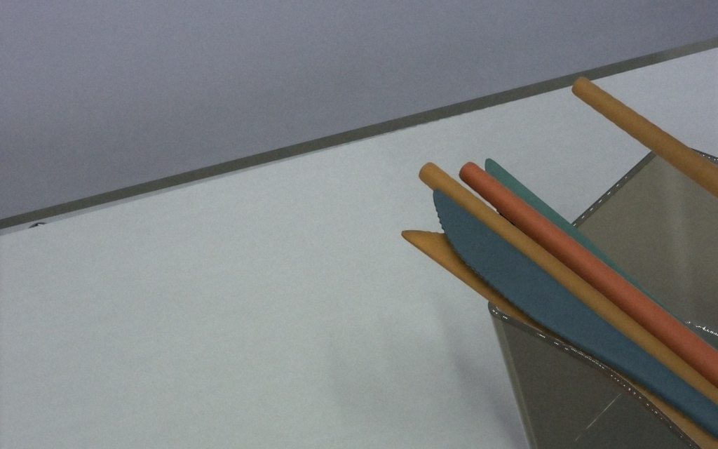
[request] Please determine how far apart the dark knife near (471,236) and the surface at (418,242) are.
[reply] 1.3 cm
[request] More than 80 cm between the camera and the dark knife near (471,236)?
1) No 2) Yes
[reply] 1
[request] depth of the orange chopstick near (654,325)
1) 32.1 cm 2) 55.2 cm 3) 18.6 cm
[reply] 1
